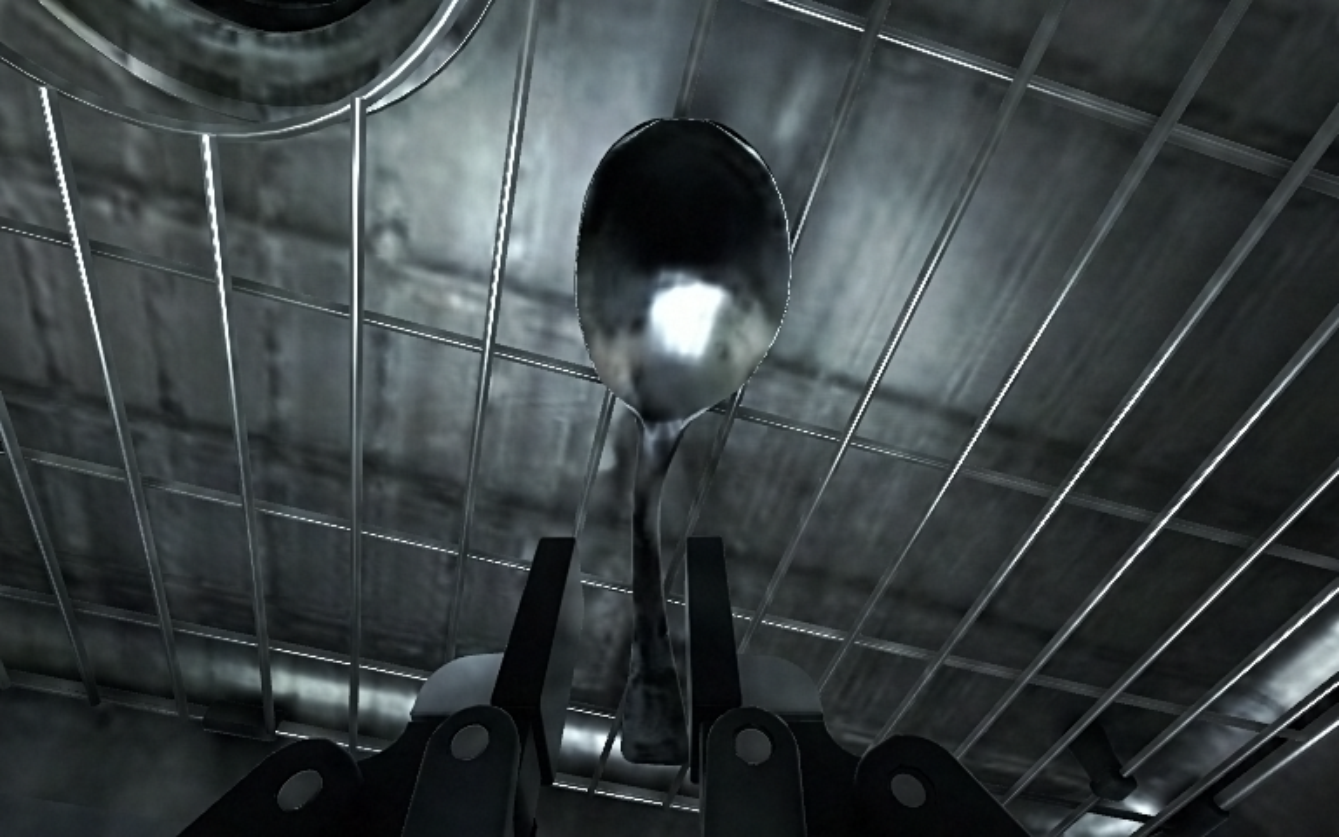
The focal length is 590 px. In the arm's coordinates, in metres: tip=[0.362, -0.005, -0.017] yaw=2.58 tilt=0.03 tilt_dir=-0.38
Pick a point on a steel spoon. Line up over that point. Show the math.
Steel spoon: pixel (682, 258)
Going straight down, the gripper lands at: (638, 532)
Error right in the picture ≈ 0.009 m
Error up in the picture ≈ 0.059 m
Picture right, in the arm's axes = (cos(yaw), sin(yaw)) = (cos(2.58), sin(2.58)) = (-0.846, 0.533)
Picture up, in the arm's axes = (-sin(yaw), cos(yaw)) = (-0.533, -0.846)
Move = error right · picture right + error up · picture up = 0.009 · (-0.846, 0.533) + 0.059 · (-0.533, -0.846) = (-0.039, -0.045) m
Target = tip + move = (0.362, -0.005) + (-0.039, -0.045) = (0.323, -0.050) m
Length of the move = √((-0.039)² + (-0.045)²) = 0.060 m
Already lined up (within 0.02 m)? 0.060 ≥ 0.02, so no
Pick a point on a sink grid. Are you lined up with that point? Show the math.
Sink grid: pixel (1202, 808)
Going straight down, the gripper lands at: (638, 532)
Error right in the picture ≈ 0.188 m
Error up in the picture ≈ -0.125 m
Picture right, in the arm's axes = (cos(yaw), sin(yaw)) = (cos(2.58), sin(2.58)) = (-0.846, 0.533)
Picture up, in the arm's axes = (-sin(yaw), cos(yaw)) = (-0.533, -0.846)
Move = error right · picture right + error up · picture up = 0.188 · (-0.846, 0.533) + (-0.125) · (-0.533, -0.846) = (-0.092, 0.206) m
Target = tip + move = (0.362, -0.005) + (-0.092, 0.206) = (0.270, 0.201) m
Length of the move = √((-0.092)² + 0.206²) = 0.226 m
Lined up (within 0.02 m)? 0.226 ≥ 0.02, so no
